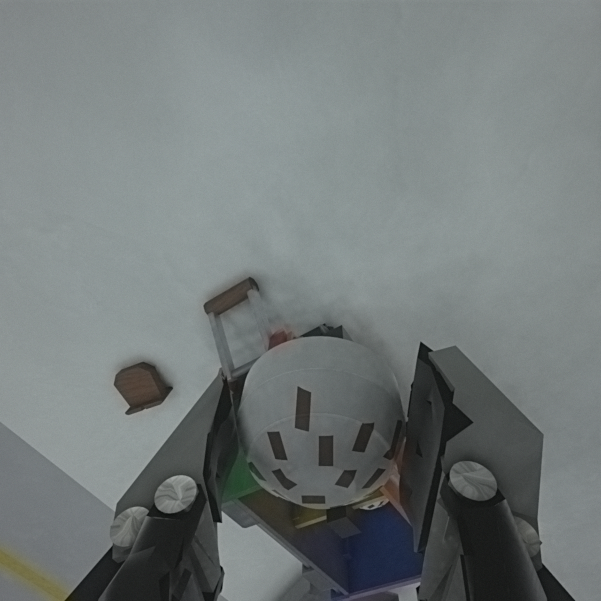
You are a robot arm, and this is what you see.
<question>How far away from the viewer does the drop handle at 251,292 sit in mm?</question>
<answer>302</answer>
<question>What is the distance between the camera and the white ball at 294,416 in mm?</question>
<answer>99</answer>
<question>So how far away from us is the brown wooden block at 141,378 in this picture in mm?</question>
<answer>355</answer>
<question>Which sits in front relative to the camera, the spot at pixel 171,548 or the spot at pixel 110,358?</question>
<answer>spot at pixel 171,548</answer>
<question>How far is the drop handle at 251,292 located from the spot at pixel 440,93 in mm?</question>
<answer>177</answer>
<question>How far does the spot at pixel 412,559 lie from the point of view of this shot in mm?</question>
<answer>324</answer>
